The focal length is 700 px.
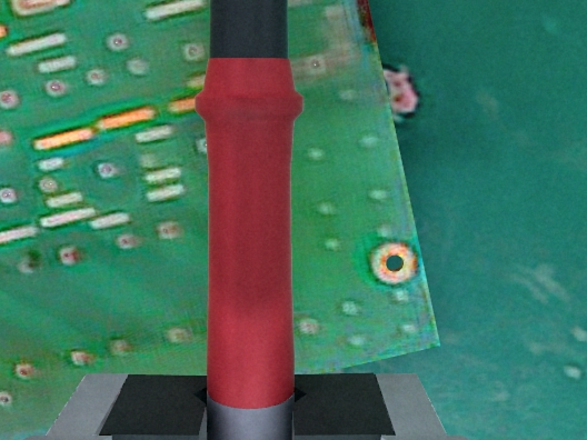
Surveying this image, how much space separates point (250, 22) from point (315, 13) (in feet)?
0.184

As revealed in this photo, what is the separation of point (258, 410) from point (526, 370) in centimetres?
11.9

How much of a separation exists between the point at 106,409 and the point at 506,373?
0.416ft

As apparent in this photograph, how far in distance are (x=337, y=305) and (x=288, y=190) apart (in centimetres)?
6.1

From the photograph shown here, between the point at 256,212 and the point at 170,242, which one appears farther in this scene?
the point at 170,242

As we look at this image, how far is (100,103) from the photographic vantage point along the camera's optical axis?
0.393 ft

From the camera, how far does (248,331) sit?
2.75 inches

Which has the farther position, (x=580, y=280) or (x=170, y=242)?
(x=580, y=280)

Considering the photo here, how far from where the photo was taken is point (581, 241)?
167 millimetres

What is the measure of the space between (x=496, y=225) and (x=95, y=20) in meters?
0.100

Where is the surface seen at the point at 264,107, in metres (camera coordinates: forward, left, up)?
(0.065, 0.003, 0.010)

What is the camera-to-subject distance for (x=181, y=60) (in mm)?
119

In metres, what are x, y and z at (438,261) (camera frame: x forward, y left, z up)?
(0.167, -0.034, -0.010)

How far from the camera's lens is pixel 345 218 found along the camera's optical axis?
12.5 cm

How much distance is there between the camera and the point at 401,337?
130 mm

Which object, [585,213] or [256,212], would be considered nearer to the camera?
[256,212]

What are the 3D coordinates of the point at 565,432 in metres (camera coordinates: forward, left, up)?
(0.176, -0.068, -0.053)

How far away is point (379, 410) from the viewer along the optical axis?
2.76 inches

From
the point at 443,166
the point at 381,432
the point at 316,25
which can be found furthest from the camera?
the point at 443,166

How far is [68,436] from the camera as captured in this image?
6.4cm

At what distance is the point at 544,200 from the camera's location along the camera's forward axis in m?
0.165

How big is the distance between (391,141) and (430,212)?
46mm

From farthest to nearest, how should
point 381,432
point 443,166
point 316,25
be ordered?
1. point 443,166
2. point 316,25
3. point 381,432
